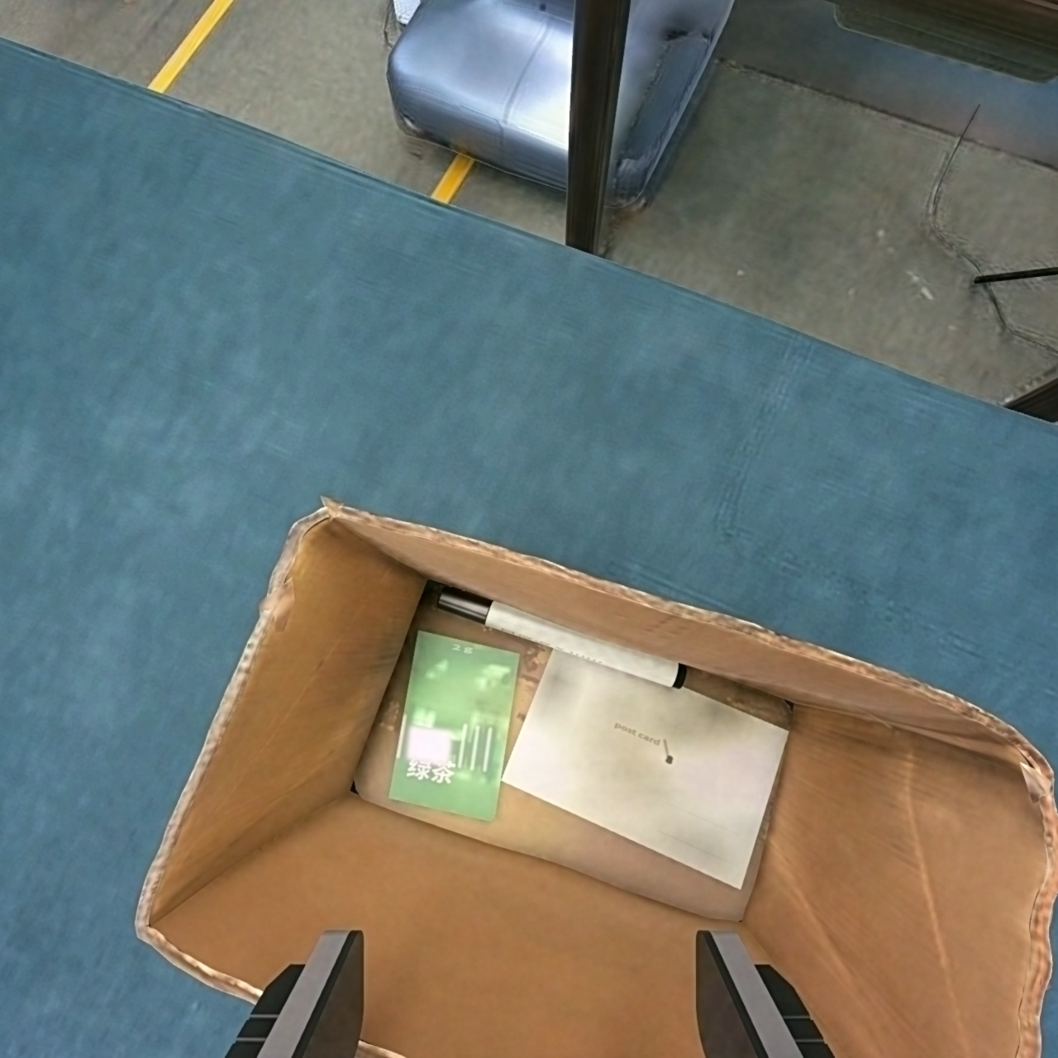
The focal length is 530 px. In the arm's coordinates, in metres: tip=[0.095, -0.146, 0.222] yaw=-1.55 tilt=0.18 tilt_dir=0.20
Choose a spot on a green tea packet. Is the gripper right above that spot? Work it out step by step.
Green tea packet: at (435, 748)
Spot straight below the gripper: (540, 752)
Gap right in the picture ≈ -0.058 m
Gap up in the picture ≈ 0.002 m
Picture right, in the arm's axes = (cos(yaw), sin(yaw)) = (cos(-1.55), sin(-1.55)) = (0.021, -1.000)
Picture up, in the arm's axes = (-sin(yaw), cos(yaw)) = (1.000, 0.021)
Move = gap right × picture right + gap up × picture up = -0.058 × (0.021, -1.000) + 0.002 × (1.000, 0.021) = (0.001, 0.058) m
Goal = tip + move = (0.095, -0.146) + (0.001, 0.058) = (0.096, -0.088) m
Distance to move = √(0.001² + 0.058²) = 0.058 m
Lined up (within 0.02 m)? 0.058 ≥ 0.02, so no
